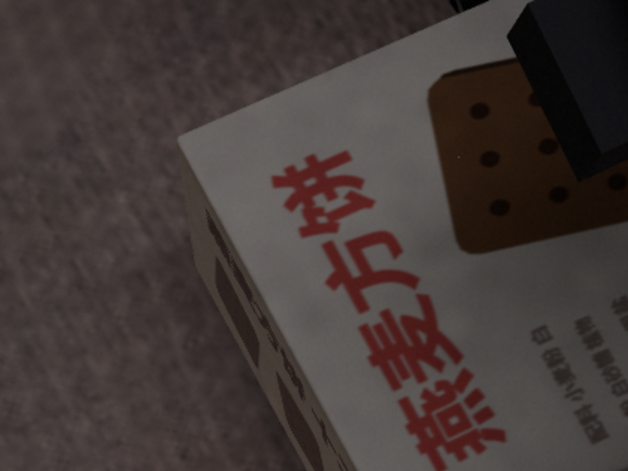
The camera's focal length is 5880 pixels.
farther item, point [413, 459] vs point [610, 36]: point [413, 459]
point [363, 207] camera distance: 1042mm
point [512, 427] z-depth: 1019mm
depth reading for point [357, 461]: 1017mm
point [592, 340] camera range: 1026mm
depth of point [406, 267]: 1035mm
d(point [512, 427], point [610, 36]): 160mm
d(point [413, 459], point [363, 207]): 51mm
